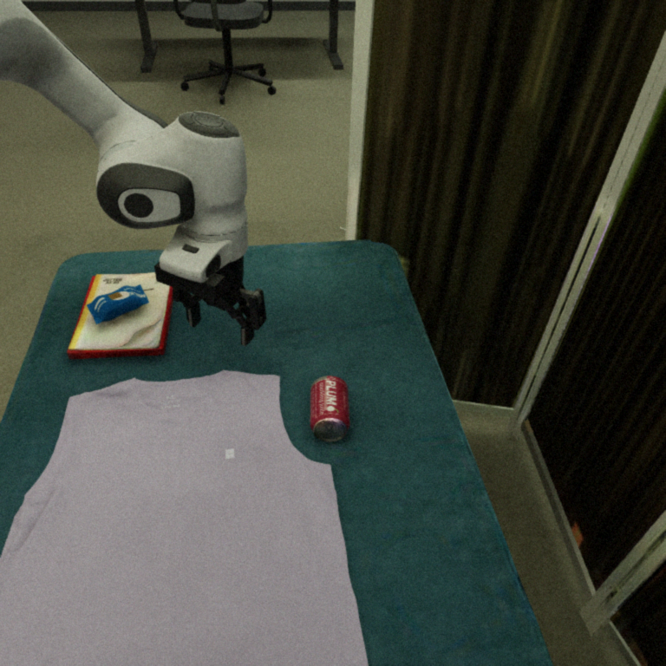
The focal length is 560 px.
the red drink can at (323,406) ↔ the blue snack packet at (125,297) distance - 17.3 inches
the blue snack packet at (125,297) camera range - 40.0 inches
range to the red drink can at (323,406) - 33.0 inches
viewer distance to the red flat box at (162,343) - 38.7 inches
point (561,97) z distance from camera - 43.0 inches
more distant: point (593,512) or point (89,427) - point (593,512)
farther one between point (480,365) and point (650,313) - point (480,365)
